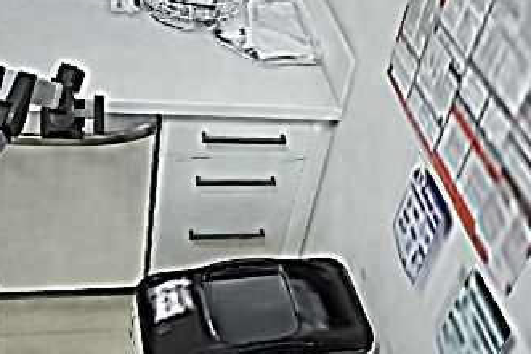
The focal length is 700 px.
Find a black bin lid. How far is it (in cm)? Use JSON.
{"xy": [321, 295], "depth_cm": 167.6}
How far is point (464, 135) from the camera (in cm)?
130.0
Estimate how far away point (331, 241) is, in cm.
204.6
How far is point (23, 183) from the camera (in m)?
1.919
